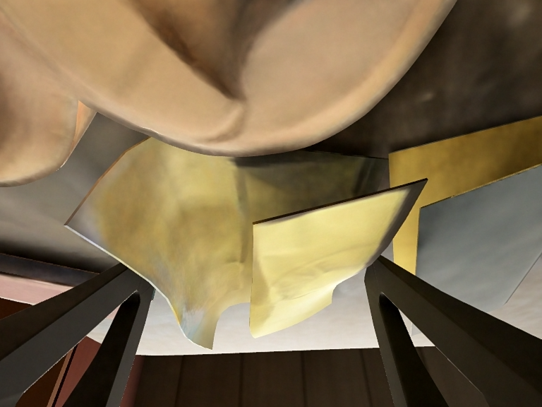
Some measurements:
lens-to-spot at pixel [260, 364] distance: 138 cm
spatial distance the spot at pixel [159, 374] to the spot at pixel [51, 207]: 155 cm
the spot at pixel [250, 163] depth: 8 cm
